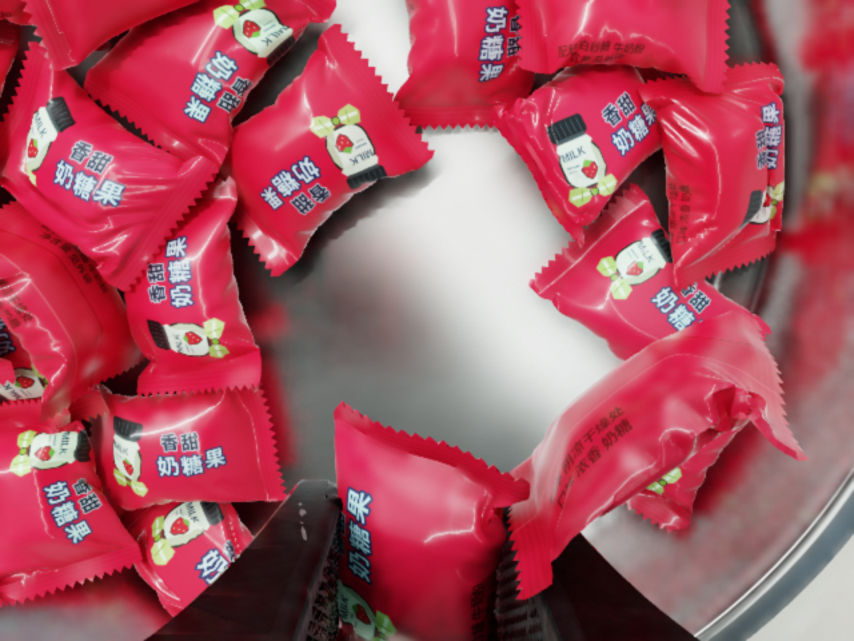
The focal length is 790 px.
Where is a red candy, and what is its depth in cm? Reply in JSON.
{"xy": [394, 566], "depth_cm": 10.5}
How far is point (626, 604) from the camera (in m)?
0.085
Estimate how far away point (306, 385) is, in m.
0.177
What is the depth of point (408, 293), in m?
0.172
